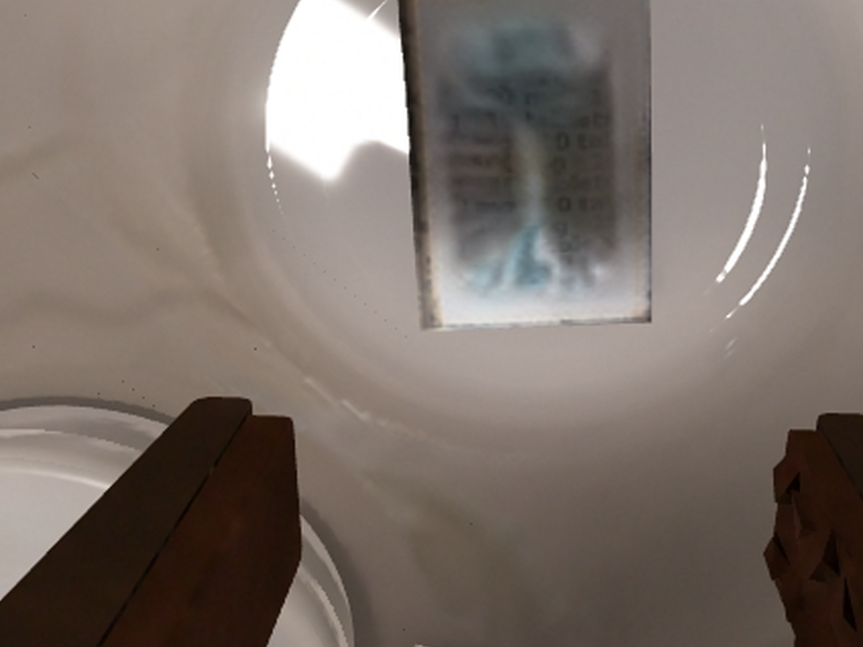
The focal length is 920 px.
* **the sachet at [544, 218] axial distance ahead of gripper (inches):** 3
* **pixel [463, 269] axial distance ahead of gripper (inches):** 3
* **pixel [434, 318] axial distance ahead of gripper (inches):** 3
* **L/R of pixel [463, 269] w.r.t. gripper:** left
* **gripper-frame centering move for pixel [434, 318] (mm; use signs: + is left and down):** (+15, +14)
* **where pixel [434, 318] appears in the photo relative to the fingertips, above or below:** above
